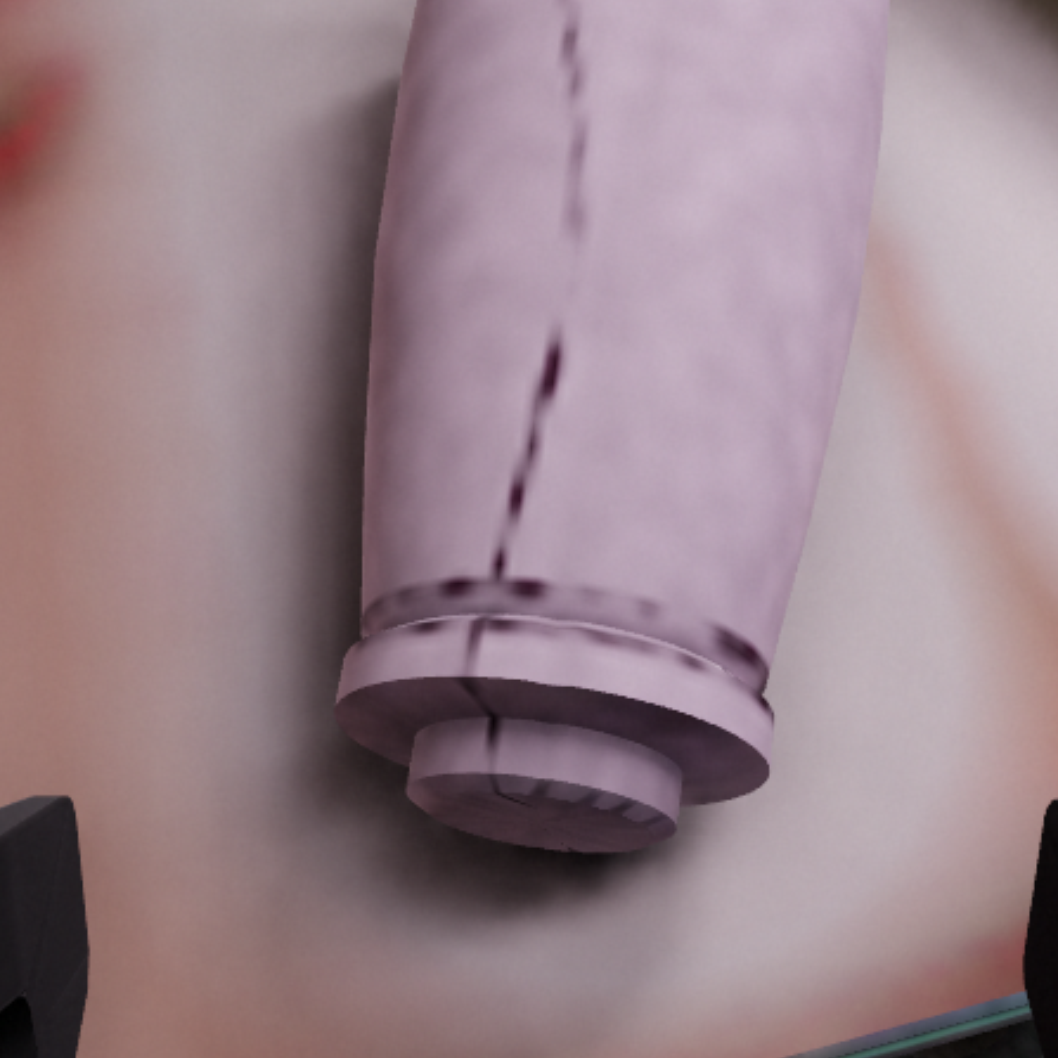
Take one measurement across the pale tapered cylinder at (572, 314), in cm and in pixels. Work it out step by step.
Real span ≈ 4.3 cm
Opposite edges: (374, 288), (849, 351)
Span in the image = sqrt((849 - 374)^2 + (351 - 288)^2) = 479 px
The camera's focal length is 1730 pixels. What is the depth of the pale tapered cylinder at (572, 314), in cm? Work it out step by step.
Distance = focal length * real span / span in the image = 1730 * 4.3 / 479 = 15.5 cm
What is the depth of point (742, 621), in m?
0.144
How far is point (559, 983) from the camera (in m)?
0.161
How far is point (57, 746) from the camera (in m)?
0.173
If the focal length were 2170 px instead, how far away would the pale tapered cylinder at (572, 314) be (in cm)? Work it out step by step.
Distance = focal length * real span / span in the image = 2170 * 4.3 / 479 = 19.5 cm
